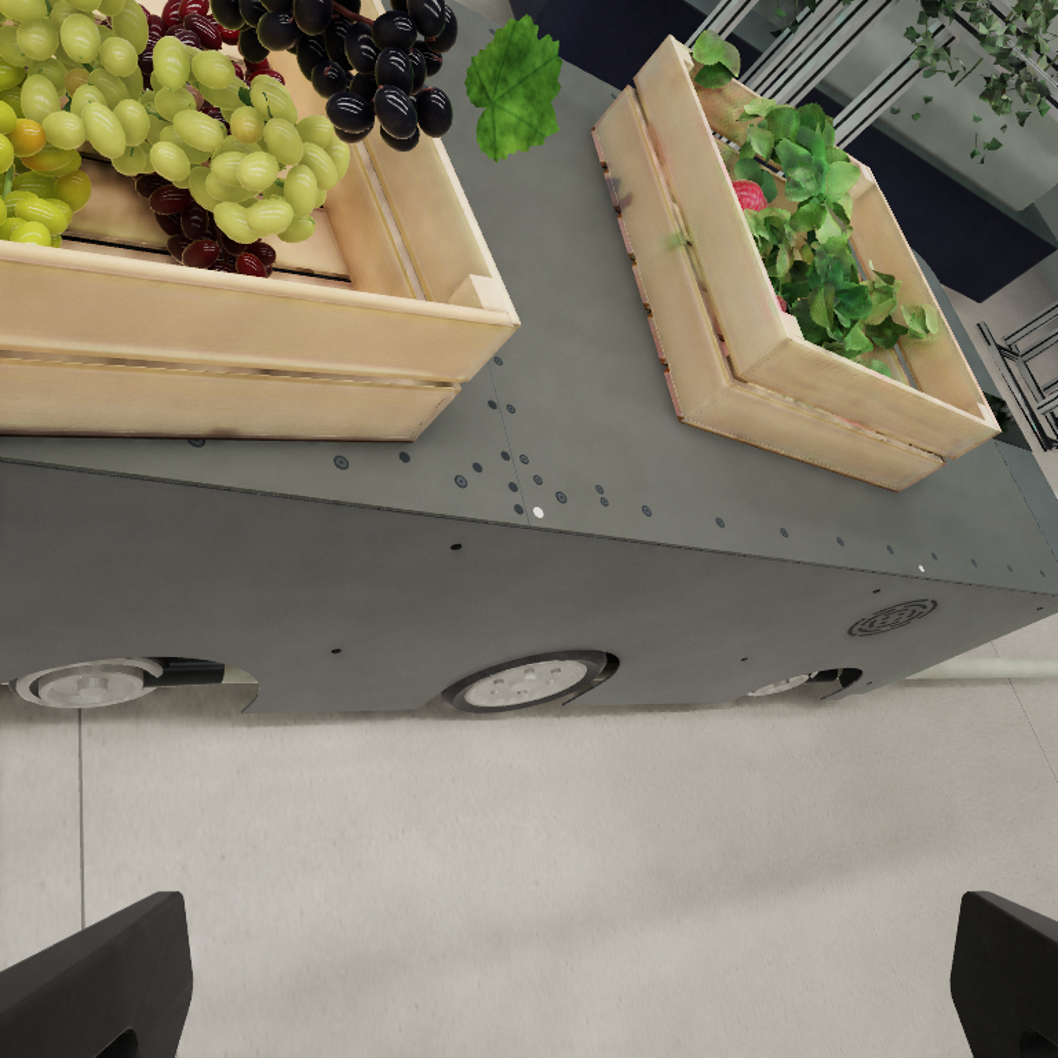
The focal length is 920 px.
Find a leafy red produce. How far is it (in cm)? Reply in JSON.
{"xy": [853, 309], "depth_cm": 84.1}
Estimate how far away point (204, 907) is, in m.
0.890
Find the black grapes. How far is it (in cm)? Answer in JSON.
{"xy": [401, 65], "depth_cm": 43.5}
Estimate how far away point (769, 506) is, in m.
0.940
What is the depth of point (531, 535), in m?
0.728
